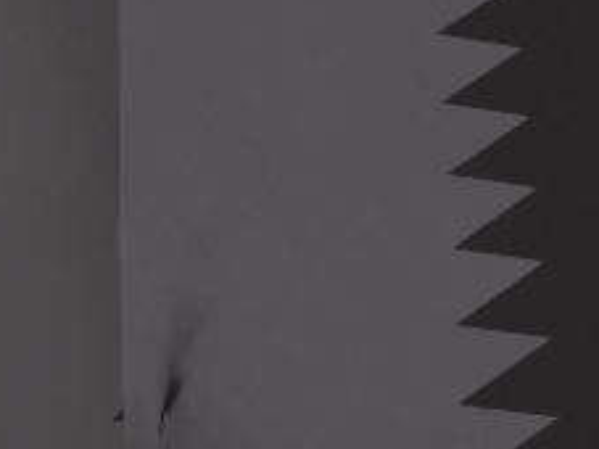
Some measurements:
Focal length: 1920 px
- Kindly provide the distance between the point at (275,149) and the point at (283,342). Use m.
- Measured point to point, the point at (275,149) and the point at (283,342) are 0.023 metres apart.
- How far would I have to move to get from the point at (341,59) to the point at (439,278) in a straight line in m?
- The actual distance between the point at (341,59) and the point at (439,278) is close to 0.029 metres.
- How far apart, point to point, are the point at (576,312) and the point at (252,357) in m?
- The distance from the point at (576,312) to the point at (252,357) is 0.039 metres.
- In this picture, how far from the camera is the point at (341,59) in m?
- The range from the camera to the point at (341,59) is 0.223 metres.
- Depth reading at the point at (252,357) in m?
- From the viewpoint of this photo, the point at (252,357) is 0.203 metres away.
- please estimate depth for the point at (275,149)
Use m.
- The camera sees the point at (275,149) at a depth of 0.214 metres.
